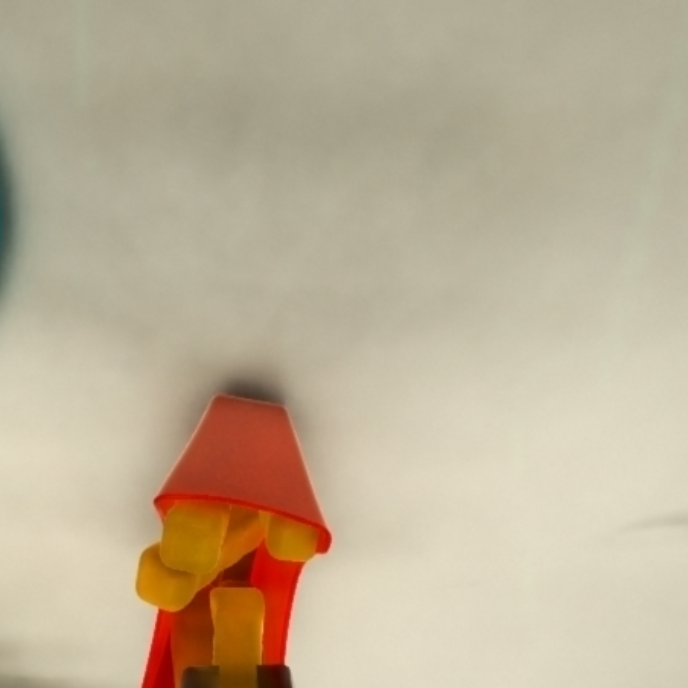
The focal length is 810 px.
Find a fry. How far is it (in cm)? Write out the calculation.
Pixel: (198, 542)
Edges: (163, 528), (223, 540)
Size in pixels = sqrt((223 - 163)**2 + (540 - 528)**2) = 61 px
Real size ~ 1.2 cm
Depth = focal length * real size / size in pixels = 810 * 1.2 / 61 = 15.9 cm
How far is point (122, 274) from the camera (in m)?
0.21
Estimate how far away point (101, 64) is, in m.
0.19
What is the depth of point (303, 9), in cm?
18.5
